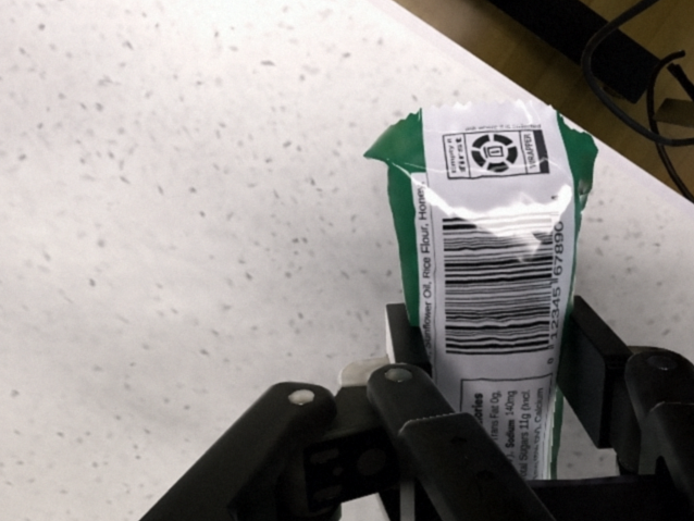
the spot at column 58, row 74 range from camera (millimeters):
237
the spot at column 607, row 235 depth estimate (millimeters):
260
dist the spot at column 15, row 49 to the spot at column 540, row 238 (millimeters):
193
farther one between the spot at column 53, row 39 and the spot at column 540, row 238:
spot at column 53, row 39
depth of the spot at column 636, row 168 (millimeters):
253
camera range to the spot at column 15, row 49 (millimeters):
234
